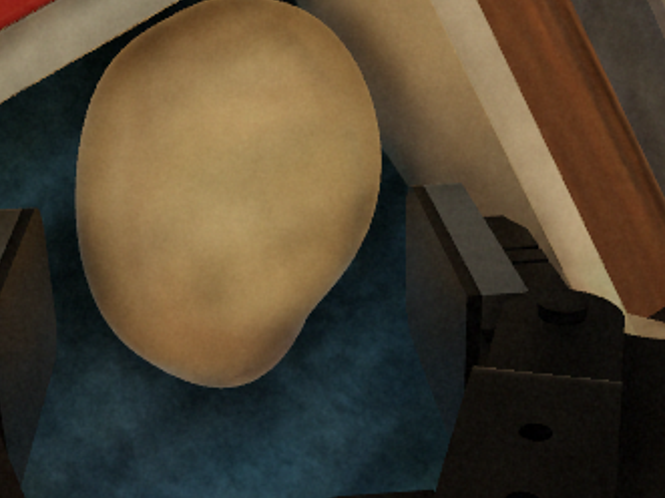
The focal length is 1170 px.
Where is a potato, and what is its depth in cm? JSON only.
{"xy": [185, 167], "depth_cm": 15.0}
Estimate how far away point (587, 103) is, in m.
0.25
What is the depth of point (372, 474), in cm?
17.8
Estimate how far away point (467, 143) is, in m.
0.16
